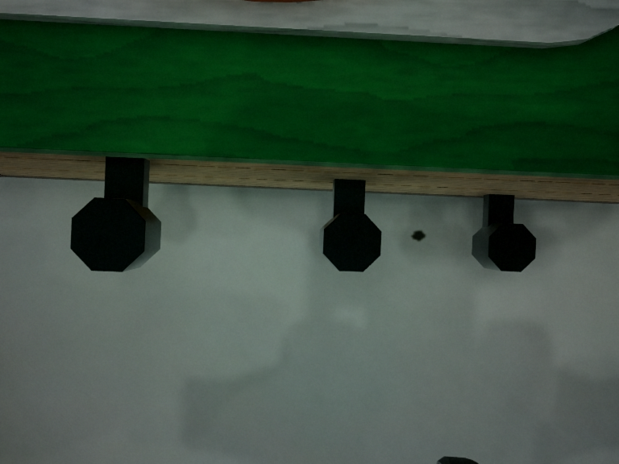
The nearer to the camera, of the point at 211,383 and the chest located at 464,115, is the chest located at 464,115.
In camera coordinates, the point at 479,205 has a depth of two hundred twenty-six millimetres.
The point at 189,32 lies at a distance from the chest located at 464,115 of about forty-eight millimetres.
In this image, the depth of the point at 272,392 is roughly two hundred twenty-four millimetres.
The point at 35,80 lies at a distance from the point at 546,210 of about one hundred seventy-four millimetres.
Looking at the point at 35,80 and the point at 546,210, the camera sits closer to the point at 35,80.
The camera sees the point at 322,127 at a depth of one hundred eleven millimetres.
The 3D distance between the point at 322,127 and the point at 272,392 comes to one hundred thirty-four millimetres.
